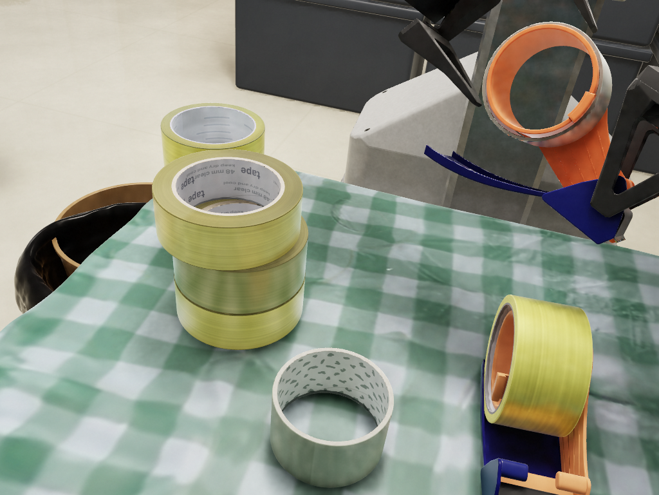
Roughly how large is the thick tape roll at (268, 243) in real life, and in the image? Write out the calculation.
True size ≈ 10.8 cm
Edges: (153, 209), (301, 209)
Apparent size = 301 - 153 = 148 px
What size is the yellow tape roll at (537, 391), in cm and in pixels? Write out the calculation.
True size ≈ 9.1 cm
Edges: (526, 430), (550, 301)
Apparent size = √((550 - 526)² + (430 - 301)²) = 131 px
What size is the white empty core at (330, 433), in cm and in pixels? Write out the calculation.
True size ≈ 9.4 cm
Edges: (328, 487), (335, 348)
Apparent size = √((335 - 328)² + (487 - 348)²) = 139 px
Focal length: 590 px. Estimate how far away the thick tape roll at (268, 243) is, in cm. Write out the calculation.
Depth = focal length · true size / apparent size = 590 · 10.8 / 148 = 43.1 cm
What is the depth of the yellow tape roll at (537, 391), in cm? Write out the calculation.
Depth = focal length · true size / apparent size = 590 · 9.1 / 131 = 41.0 cm
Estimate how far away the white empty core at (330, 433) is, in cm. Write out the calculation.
Depth = focal length · true size / apparent size = 590 · 9.4 / 139 = 39.9 cm
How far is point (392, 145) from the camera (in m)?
1.006
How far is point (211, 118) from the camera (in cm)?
56.7
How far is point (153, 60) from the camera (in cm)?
213.6
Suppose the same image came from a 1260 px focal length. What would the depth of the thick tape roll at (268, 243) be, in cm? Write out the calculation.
Depth = focal length · true size / apparent size = 1260 · 10.8 / 148 = 91.9 cm
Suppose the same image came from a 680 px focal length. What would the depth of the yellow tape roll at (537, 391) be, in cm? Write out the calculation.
Depth = focal length · true size / apparent size = 680 · 9.1 / 131 = 47.2 cm
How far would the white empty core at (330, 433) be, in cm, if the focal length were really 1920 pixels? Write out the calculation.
Depth = focal length · true size / apparent size = 1920 · 9.4 / 139 = 129.8 cm
